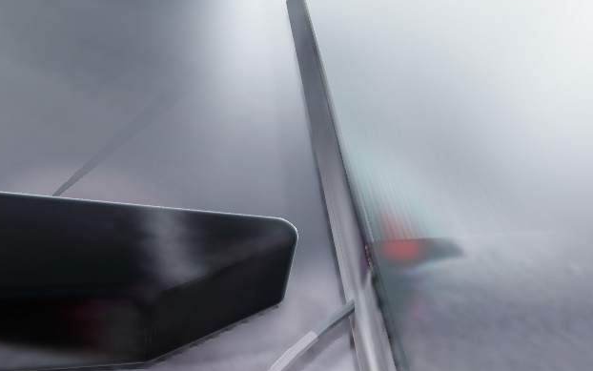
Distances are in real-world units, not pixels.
Between the point at <68, 295> and the point at <104, 41>, the distance is 20.0 centimetres.
Between the point at <372, 124> and the black angular block at <35, 278>, the distance is 13.1 centimetres.
Between the point at <582, 11> and the point at <306, 231>, the distance is 26.0 centimetres.
